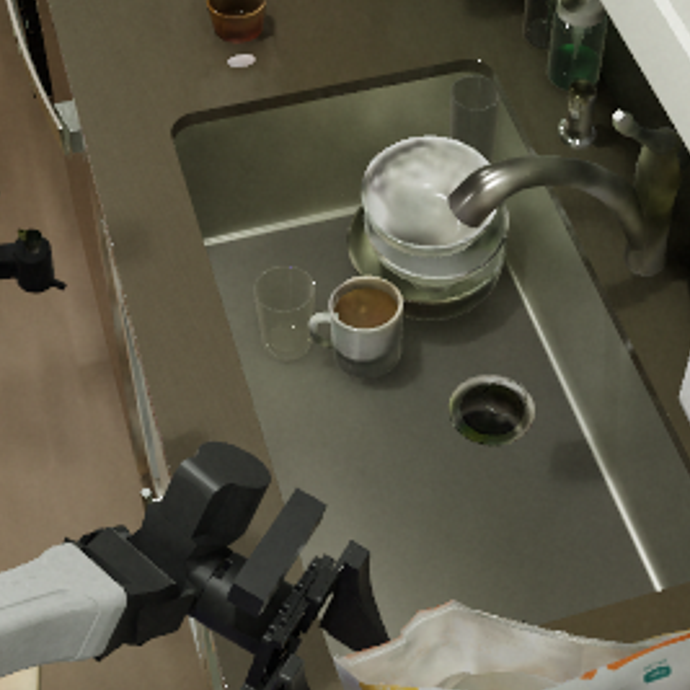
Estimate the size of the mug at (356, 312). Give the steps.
Real size ≈ 11.6 cm
Edge pixels: (356, 277), (356, 376)
Size in pixels = 376 - 277 = 99 px
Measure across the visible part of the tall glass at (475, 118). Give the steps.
Real size ≈ 5.8 cm
Edge pixels: (449, 118), (498, 118)
Size in pixels = 498 - 449 = 49 px
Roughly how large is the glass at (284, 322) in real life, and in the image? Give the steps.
Real size ≈ 11.2 cm
Edge pixels: (284, 266), (284, 361)
Size in pixels = 361 - 266 = 95 px
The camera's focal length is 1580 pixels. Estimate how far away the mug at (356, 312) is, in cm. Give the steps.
Distance = focal length * real size / size in pixels = 1580 * 11.6 / 99 = 185.1 cm
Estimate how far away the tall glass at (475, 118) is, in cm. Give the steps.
Distance = focal length * real size / size in pixels = 1580 * 5.8 / 49 = 187.0 cm
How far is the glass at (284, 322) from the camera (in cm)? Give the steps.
Distance = focal length * real size / size in pixels = 1580 * 11.2 / 95 = 186.3 cm
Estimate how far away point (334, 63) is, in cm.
186.0
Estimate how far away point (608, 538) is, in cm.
171.5
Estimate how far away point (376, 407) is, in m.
1.814
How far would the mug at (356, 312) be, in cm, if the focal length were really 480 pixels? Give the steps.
Distance = focal length * real size / size in pixels = 480 * 11.6 / 99 = 56.2 cm
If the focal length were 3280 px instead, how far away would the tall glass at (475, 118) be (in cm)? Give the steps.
Distance = focal length * real size / size in pixels = 3280 * 5.8 / 49 = 388.2 cm
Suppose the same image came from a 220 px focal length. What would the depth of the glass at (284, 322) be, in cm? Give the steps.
Distance = focal length * real size / size in pixels = 220 * 11.2 / 95 = 25.9 cm
